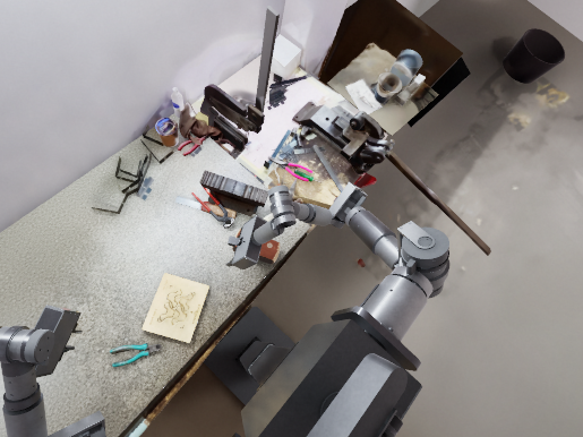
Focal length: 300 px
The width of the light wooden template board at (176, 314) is 0.174 meters.
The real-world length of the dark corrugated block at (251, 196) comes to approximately 0.253 meters.
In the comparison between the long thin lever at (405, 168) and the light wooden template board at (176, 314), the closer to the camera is the light wooden template board.
